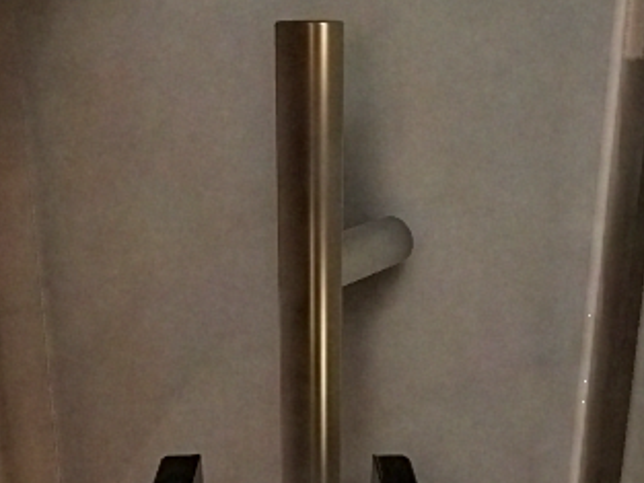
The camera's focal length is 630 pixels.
- From the camera, how far is the spot at <566, 420>? [millimetres]
- roughly 120 millimetres
- Is the spot at <616, 97> nearer the camera than the spot at <431, 112>, or is it the reverse?
- the spot at <616, 97>
- The spot at <241, 366> or the spot at <573, 424>, farther from camera?
- the spot at <241, 366>
- I'm checking: the spot at <9, 218> further than 200 millimetres from the camera? True or false?
- true
- If you measured straight from the spot at <241, 366> to the spot at <447, 331> with a ruler, what would you get? [millimetres]
- roughly 75 millimetres
